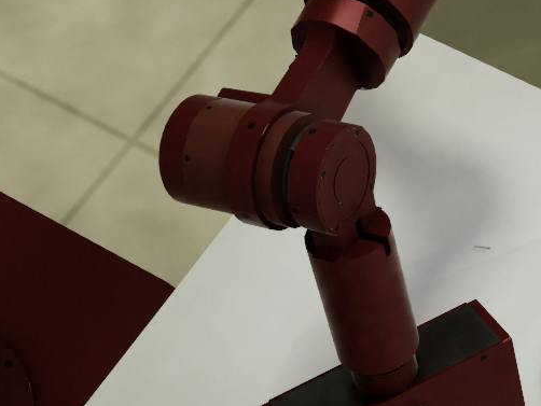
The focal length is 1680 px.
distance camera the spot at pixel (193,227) 2.18 m.
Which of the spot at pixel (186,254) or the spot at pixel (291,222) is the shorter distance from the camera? The spot at pixel (291,222).
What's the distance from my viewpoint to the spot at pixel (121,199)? 2.21 m.
